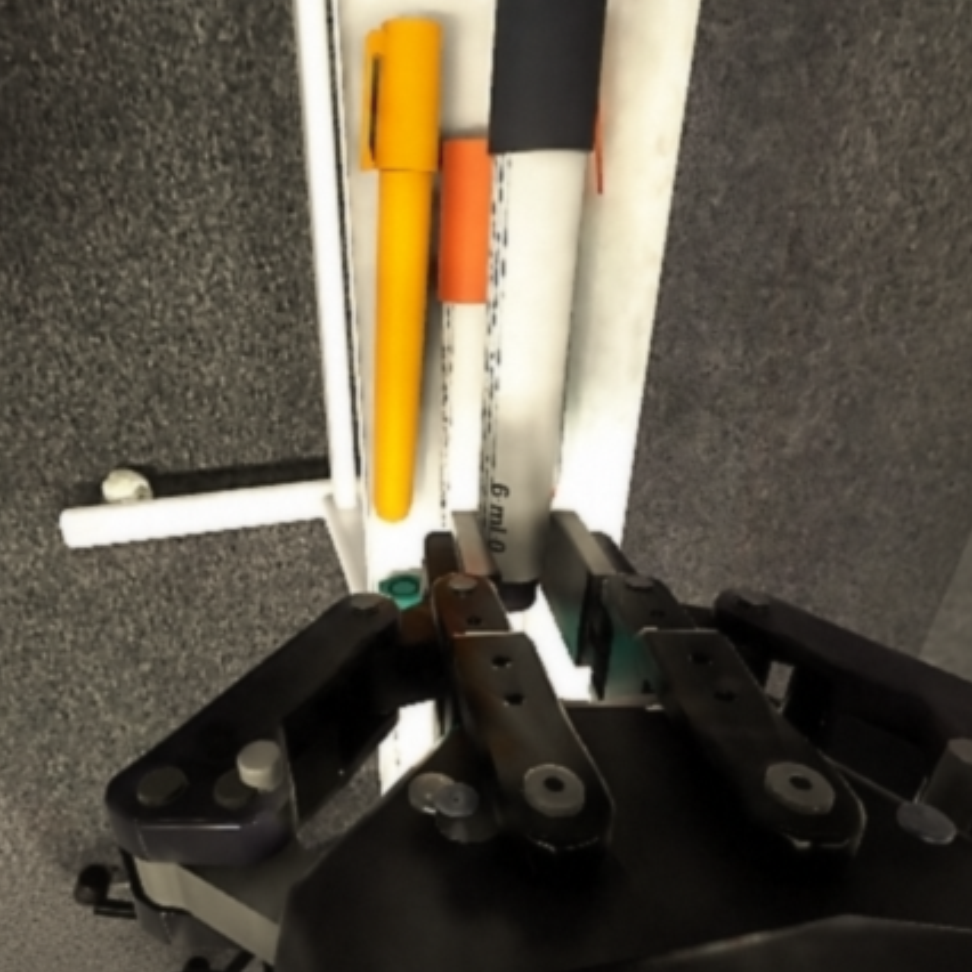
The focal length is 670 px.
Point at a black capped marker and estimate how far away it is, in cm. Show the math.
Pixel: (509, 430)
Edge pixels: (484, 376), (563, 384)
Size in pixels = sqrt((563 - 484)**2 + (384 - 376)**2) = 79 px
Physical size ~ 1.7 cm
Distance from the camera = focal length * physical size / size in pixels = 670 * 1.7 / 79 = 14.4 cm
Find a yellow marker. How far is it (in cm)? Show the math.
Pixel: (391, 430)
Edge pixels: (388, 522), (406, 171)
Size in pixels = sqrt((406 - 388)**2 + (522 - 171)**2) = 351 px
Physical size ~ 10.3 cm
Distance from the camera = focal length * physical size / size in pixels = 670 * 10.3 / 351 = 19.7 cm
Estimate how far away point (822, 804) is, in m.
0.07
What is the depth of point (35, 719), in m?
1.14
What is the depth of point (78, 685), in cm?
112.7
